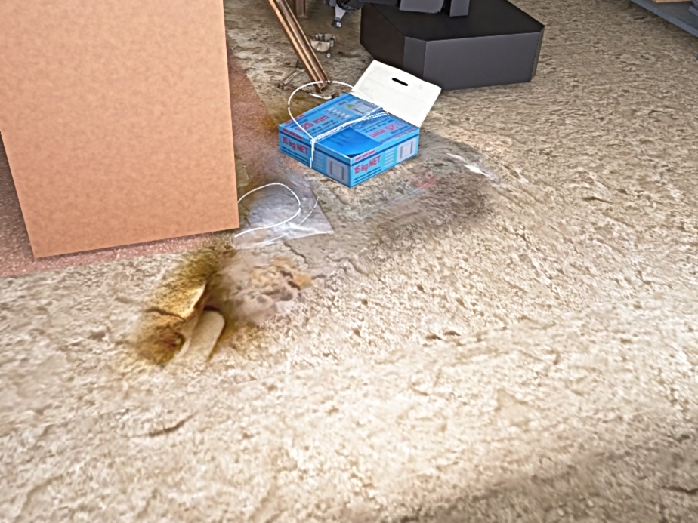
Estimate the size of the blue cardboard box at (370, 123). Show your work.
Real size ≈ 52.2 cm
Endpoints: (307, 166), (430, 83)
Apparent size = √((430 − 307)² + (166 − 83)²) = 148 px
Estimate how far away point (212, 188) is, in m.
1.992
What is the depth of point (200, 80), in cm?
180.7
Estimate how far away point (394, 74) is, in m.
2.606
